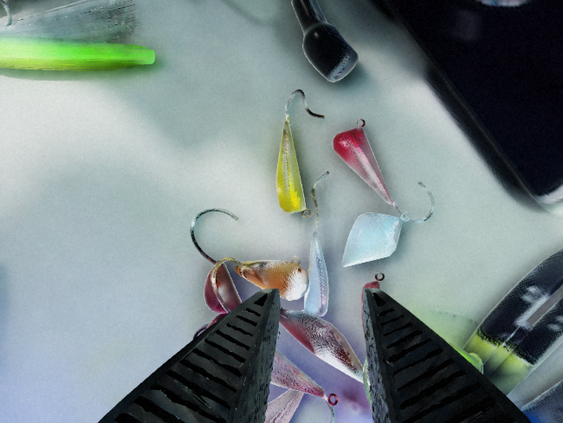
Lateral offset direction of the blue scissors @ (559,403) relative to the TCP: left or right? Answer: right
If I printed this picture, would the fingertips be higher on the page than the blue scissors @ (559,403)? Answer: yes
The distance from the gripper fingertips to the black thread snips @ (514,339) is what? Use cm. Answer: 10.8 centimetres
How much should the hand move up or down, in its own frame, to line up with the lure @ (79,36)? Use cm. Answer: up 5.1 centimetres
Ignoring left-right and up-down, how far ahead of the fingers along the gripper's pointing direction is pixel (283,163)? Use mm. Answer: 67 millimetres
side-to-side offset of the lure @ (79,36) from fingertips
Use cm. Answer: left 11.5 centimetres
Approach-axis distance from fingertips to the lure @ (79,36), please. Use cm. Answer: 10.7 centimetres
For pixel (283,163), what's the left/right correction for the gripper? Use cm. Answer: left 1.8 centimetres
